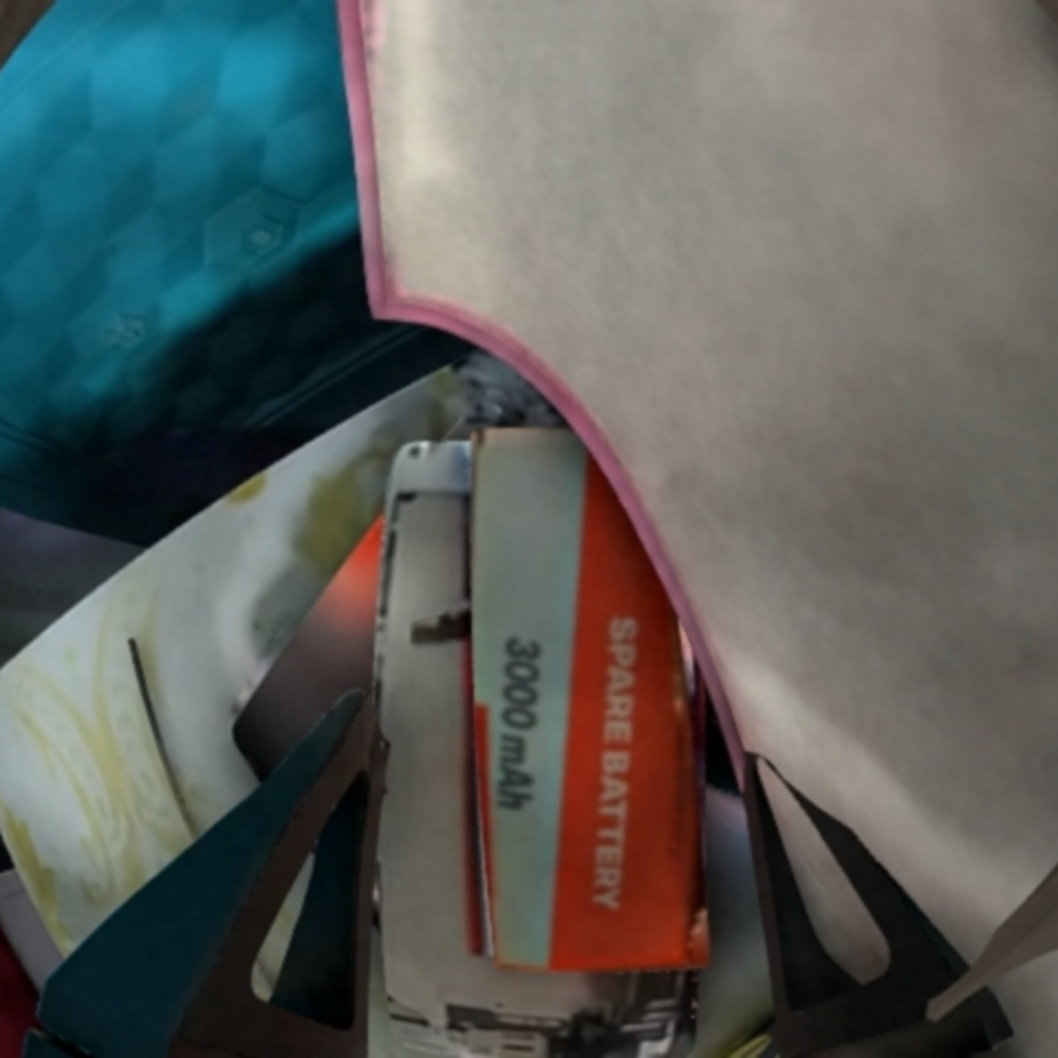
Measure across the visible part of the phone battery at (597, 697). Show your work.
Actual size ≈ 4.4 cm
Edges: (474, 706), (687, 691)
Size in the image = √((687 − 474)² + (706 − 691)²) = 214 px
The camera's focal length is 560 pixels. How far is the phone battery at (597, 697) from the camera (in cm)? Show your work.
Distance = focal length × actual size / size in the image = 560 × 4.4 / 214 = 11.5 cm
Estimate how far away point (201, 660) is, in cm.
12.3
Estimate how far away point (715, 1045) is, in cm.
10.4
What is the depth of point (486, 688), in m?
0.111
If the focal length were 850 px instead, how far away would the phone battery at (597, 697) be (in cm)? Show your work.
Distance = focal length × actual size / size in the image = 850 × 4.4 / 214 = 17.5 cm
